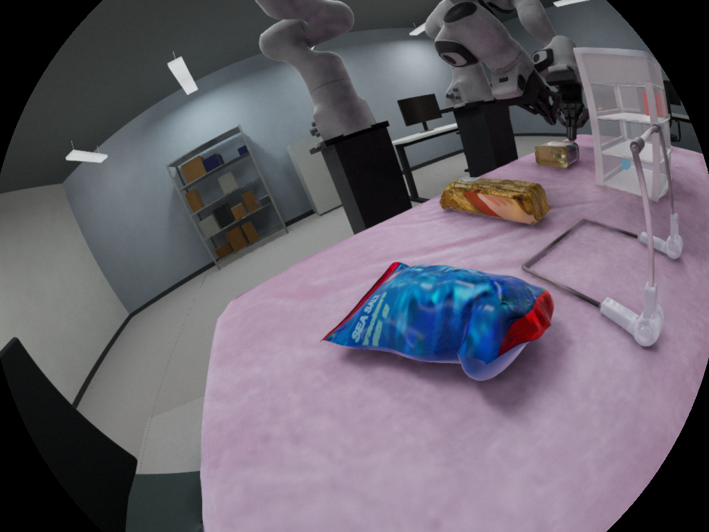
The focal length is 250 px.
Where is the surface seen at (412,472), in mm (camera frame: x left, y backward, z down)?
(-33, -107, 118)

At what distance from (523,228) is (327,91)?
0.502 metres

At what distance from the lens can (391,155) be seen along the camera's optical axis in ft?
1.871

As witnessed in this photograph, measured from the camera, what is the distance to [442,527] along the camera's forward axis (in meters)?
0.072

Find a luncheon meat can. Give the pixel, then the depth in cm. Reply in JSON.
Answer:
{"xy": [554, 149], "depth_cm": 40.3}

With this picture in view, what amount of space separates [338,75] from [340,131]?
0.146 m

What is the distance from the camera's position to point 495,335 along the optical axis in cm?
10.7

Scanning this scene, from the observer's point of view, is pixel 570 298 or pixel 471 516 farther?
pixel 570 298

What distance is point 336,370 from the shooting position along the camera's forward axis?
0.200 meters

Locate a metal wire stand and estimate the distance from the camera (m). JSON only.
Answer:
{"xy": [616, 314], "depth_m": 0.113}

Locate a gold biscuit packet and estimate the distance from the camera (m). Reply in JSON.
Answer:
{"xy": [530, 199], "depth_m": 0.248}

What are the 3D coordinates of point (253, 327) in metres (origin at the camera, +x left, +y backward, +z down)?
(0.133, -0.305, 0.081)

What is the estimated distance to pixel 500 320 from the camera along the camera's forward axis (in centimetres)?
10.9

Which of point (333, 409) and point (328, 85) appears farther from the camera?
point (328, 85)

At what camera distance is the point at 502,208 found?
0.295 m

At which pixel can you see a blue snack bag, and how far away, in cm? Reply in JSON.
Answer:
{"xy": [420, 321], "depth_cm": 15.6}

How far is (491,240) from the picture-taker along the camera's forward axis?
282mm

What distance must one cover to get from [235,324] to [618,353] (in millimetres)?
425

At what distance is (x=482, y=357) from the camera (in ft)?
0.349

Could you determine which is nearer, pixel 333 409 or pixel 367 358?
pixel 333 409

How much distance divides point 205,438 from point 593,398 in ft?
0.990
